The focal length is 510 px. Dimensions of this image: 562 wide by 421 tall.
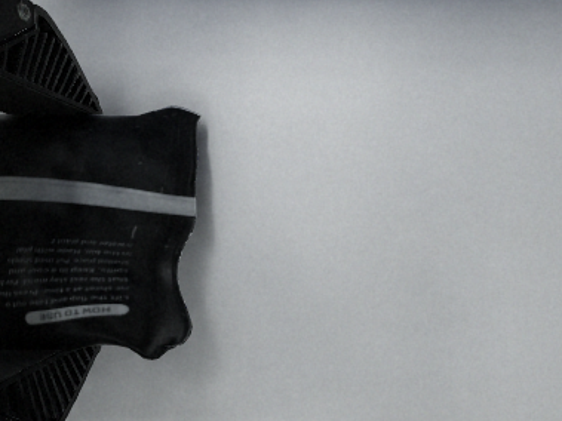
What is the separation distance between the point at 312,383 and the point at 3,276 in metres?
0.110

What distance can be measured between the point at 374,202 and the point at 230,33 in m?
0.084

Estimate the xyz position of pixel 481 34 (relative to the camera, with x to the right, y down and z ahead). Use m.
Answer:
(0.074, -0.065, 0.185)

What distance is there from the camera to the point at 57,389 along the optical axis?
0.148m

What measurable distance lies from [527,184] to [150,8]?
15.7 centimetres

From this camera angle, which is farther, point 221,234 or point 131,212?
point 221,234

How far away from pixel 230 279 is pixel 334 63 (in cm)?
9.0

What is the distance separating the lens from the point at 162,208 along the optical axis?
16.9 centimetres

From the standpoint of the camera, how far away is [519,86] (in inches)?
7.21

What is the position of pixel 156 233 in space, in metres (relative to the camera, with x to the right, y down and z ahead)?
(-0.041, 0.007, 0.167)

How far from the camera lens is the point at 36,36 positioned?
14.1 centimetres

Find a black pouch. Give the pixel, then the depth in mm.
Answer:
(97, 261), 156 mm

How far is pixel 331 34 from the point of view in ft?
0.624

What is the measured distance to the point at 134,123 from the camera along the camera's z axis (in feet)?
0.563

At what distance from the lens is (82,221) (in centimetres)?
15.7

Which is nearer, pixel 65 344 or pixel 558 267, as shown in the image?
pixel 65 344

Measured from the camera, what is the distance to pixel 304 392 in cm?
19.0
